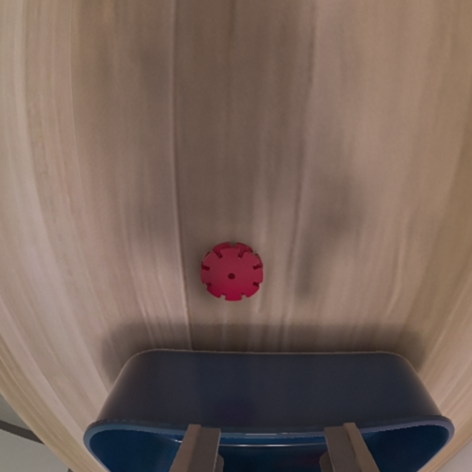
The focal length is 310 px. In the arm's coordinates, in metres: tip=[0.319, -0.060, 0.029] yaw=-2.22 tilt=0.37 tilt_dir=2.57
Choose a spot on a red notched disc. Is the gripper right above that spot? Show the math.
Red notched disc: pixel (242, 268)
Spot straight below the gripper: (264, 308)
Offset right in the image ≈ -0.011 m
Offset up in the image ≈ 0.032 m
Image right, in the arm's axes = (cos(yaw), sin(yaw)) = (cos(-2.22), sin(-2.22)) = (-0.605, -0.797)
Image up, in the arm's axes = (-sin(yaw), cos(yaw)) = (0.797, -0.605)
Move = offset right · image right + offset up · image up = -0.011 · (-0.605, -0.797) + 0.032 · (0.797, -0.605) = (0.032, -0.011) m
New position = tip + move = (0.319, -0.060) + (0.032, -0.011) = (0.351, -0.071) m
Distance to move = √(0.032² + (-0.011)²) = 0.034 m
Lined up (within 0.02 m)? 0.034 ≥ 0.02, so no
